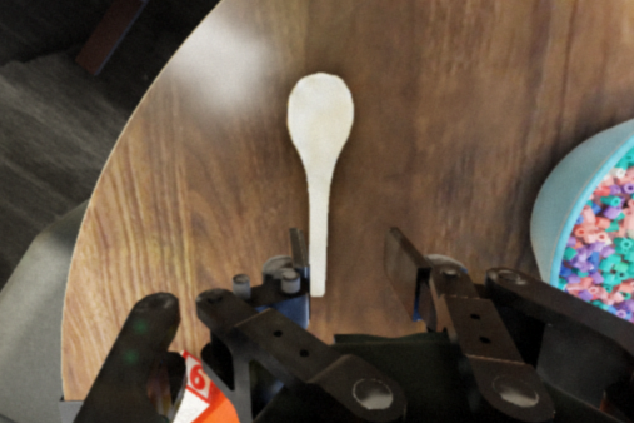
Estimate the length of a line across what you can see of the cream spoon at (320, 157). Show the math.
Actual span: about 14.4 cm
Edges: (320, 72), (320, 296)
Span in pixels = 296 - 72 = 224 px
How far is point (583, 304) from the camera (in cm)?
10.4
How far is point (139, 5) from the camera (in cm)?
103.4
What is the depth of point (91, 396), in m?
0.080
